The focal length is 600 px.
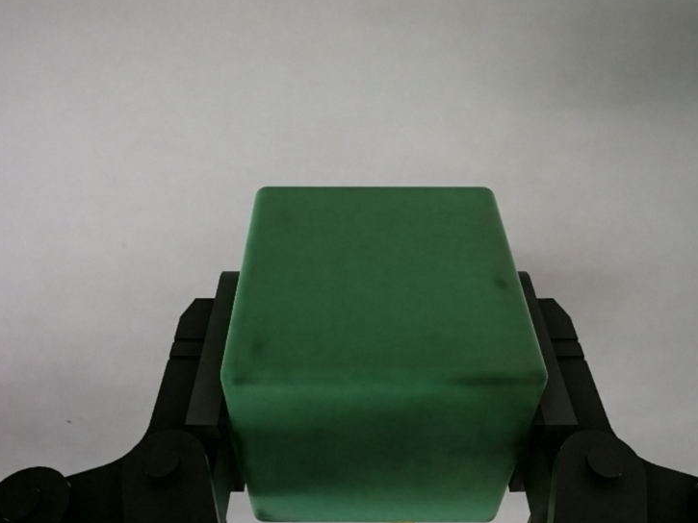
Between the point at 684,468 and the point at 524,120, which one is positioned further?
the point at 684,468

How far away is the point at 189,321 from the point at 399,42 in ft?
0.428

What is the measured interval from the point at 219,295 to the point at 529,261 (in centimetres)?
18.8

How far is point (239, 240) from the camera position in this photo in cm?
25.9

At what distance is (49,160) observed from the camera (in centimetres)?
23.1

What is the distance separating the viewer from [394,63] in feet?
0.677

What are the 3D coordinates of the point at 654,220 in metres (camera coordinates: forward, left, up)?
(0.254, -0.129, 0.017)

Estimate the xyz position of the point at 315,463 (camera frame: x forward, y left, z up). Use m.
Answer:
(0.099, 0.006, -0.034)

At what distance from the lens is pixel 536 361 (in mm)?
86

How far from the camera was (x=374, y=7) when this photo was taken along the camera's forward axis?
0.193 meters

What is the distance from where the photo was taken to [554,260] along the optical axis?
268mm

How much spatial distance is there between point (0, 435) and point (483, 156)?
0.328 m

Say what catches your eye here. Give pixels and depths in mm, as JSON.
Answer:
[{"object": "green block", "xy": [427, 336], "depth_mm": 89}]

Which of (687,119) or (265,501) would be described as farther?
(687,119)

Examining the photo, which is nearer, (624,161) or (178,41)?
(178,41)

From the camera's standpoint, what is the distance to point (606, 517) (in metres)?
0.081

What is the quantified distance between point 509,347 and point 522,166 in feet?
0.530

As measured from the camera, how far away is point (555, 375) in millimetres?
100
